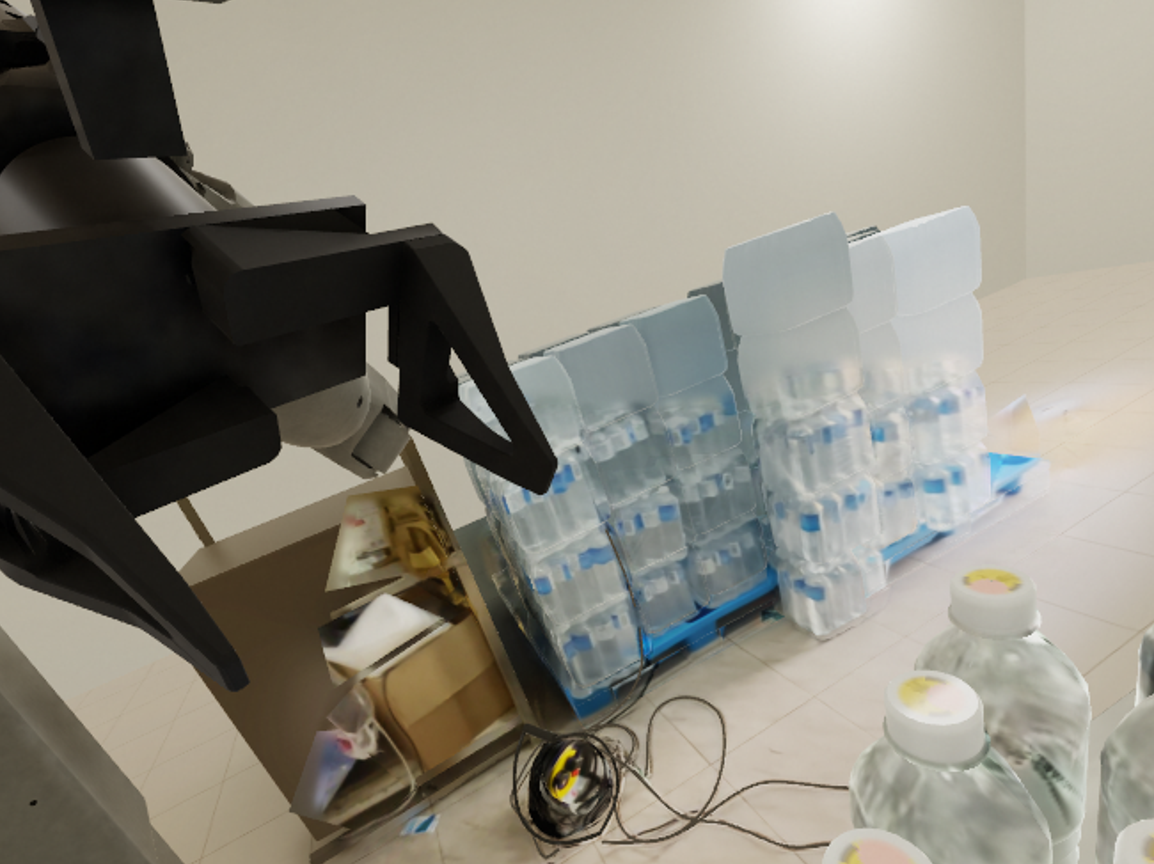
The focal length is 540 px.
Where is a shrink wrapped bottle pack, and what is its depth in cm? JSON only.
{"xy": [790, 380], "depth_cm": 143.6}
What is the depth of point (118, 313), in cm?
13.3
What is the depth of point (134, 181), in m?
0.14
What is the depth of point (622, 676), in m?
1.71
